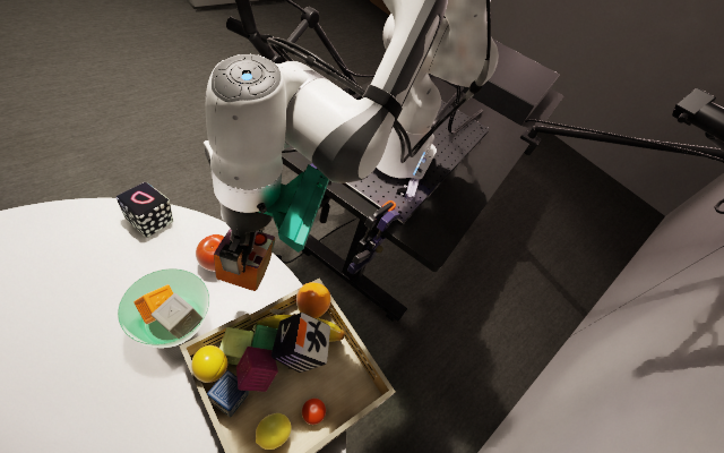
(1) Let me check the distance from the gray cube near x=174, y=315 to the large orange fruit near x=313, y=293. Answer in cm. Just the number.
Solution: 25.3
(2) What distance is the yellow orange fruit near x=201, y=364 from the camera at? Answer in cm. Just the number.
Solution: 63.7
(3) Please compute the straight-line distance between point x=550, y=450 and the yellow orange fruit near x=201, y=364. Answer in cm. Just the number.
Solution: 89.2
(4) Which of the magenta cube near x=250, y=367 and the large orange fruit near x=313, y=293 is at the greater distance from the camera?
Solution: large orange fruit
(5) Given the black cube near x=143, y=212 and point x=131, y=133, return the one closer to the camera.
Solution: black cube near x=143, y=212
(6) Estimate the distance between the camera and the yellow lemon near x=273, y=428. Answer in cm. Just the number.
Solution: 63.5
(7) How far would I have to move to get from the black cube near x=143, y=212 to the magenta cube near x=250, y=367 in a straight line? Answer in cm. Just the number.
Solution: 42.2
